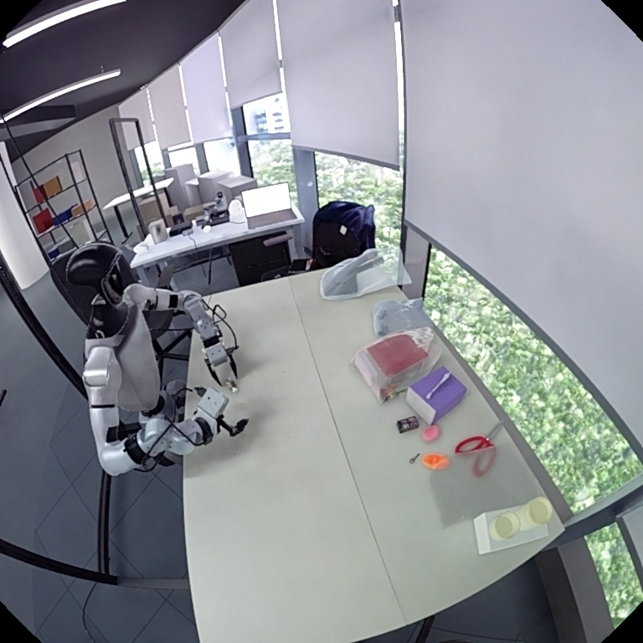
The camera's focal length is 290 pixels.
<question>What's the z-distance of the clear plastic bag located at [405, 350] from the camera (cm)? Answer in JSON.</question>
<answer>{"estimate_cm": 74}</answer>
<question>Point [140, 342] and point [243, 415]: which is further from the camera? Answer in JSON.</question>
<answer>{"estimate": "point [243, 415]"}</answer>
<question>depth of point [113, 381]
Use cm. Answer in JSON.</question>
<answer>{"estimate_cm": 50}</answer>
<question>Need to know the nearer one: point [319, 237] or point [213, 625]. Answer in JSON.</question>
<answer>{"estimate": "point [213, 625]"}</answer>
<question>What's the camera's distance to point [288, 597] (cm)? Answer in JSON.</question>
<answer>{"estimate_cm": 39}</answer>
<question>Point [332, 480] closer than 30 cm to the lens? Answer in JSON.</question>
<answer>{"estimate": false}</answer>
<question>Distance from point [332, 480] to point [243, 415] (cm)? Answer in JSON.</question>
<answer>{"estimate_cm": 30}</answer>
